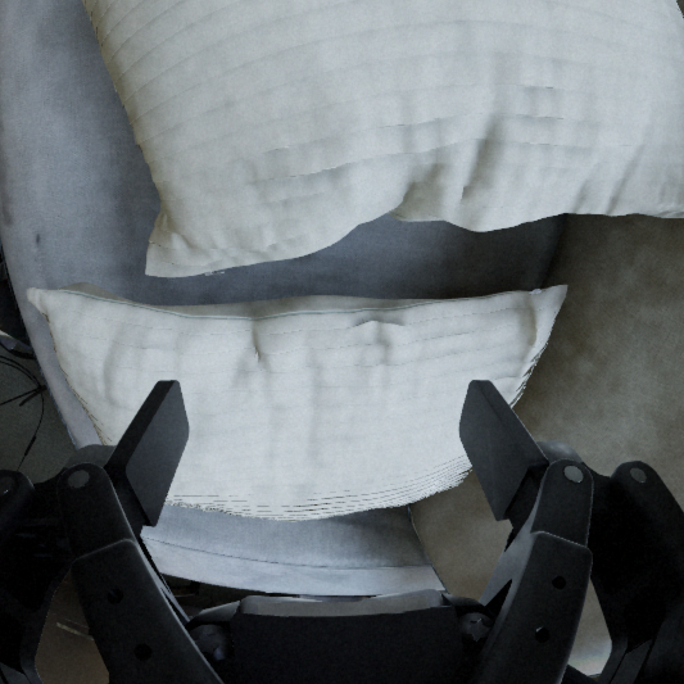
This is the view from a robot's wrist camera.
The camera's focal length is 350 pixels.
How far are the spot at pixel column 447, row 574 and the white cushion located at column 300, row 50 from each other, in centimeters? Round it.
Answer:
66
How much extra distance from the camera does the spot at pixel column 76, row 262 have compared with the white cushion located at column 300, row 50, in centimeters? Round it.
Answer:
18
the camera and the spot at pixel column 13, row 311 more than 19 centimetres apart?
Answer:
yes
